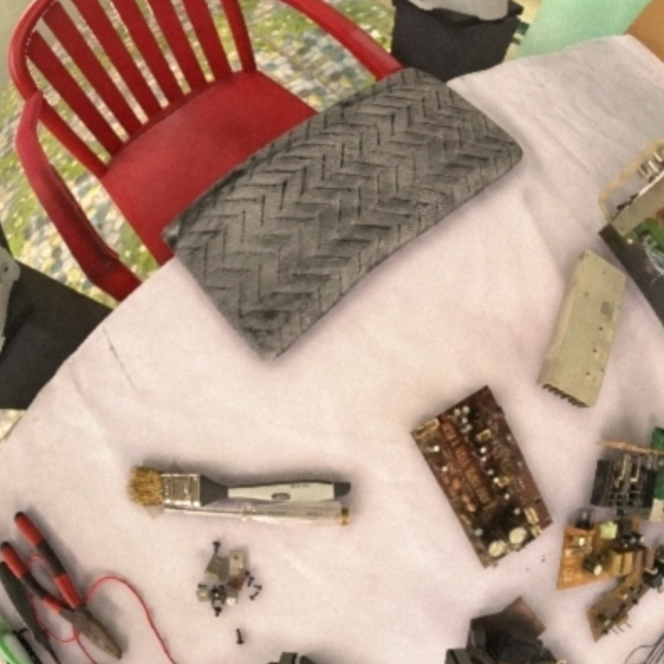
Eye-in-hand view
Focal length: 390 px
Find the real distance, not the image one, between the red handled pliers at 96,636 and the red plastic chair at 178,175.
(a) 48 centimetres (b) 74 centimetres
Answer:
b
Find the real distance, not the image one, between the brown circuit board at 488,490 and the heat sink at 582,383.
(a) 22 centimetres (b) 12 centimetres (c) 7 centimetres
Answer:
b
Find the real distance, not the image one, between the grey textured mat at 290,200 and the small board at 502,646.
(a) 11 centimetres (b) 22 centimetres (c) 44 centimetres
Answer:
c
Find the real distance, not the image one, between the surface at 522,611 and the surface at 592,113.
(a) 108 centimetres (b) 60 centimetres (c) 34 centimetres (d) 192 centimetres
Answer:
b
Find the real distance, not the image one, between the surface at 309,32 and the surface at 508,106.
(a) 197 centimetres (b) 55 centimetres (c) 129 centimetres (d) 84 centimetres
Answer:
c
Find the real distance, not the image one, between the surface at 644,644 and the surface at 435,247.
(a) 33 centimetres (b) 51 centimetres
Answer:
b
